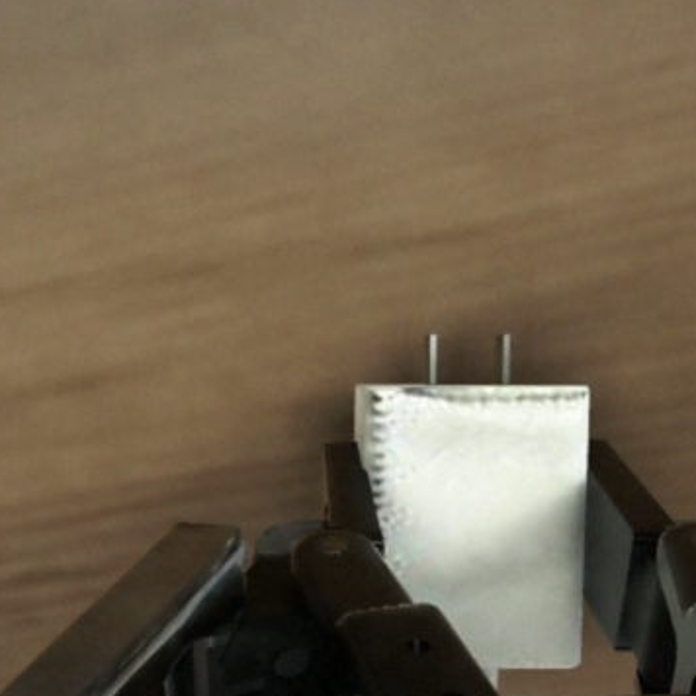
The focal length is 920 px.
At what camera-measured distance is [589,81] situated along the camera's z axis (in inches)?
6.81

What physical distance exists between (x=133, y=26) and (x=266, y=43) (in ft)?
0.08

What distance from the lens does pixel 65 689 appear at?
0.286ft

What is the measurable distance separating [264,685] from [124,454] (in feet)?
0.24

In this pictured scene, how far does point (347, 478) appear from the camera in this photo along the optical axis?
0.15 m

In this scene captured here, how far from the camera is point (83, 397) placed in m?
0.17

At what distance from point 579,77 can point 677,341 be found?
0.05 meters

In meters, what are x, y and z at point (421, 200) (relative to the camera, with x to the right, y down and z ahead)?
(0.013, -0.027, 0.174)

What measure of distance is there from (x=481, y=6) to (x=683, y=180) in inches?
1.90

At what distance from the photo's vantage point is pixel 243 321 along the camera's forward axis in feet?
0.57

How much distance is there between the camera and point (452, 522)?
15.2cm

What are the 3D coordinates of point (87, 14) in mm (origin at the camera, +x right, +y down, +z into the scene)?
(-46, -58, 165)

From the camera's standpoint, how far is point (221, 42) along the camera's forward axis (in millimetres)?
167

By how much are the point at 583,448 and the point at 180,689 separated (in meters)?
0.08

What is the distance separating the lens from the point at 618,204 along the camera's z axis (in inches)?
6.96

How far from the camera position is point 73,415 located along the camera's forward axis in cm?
17.6

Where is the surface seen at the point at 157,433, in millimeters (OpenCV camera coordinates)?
(-37, 17, 177)
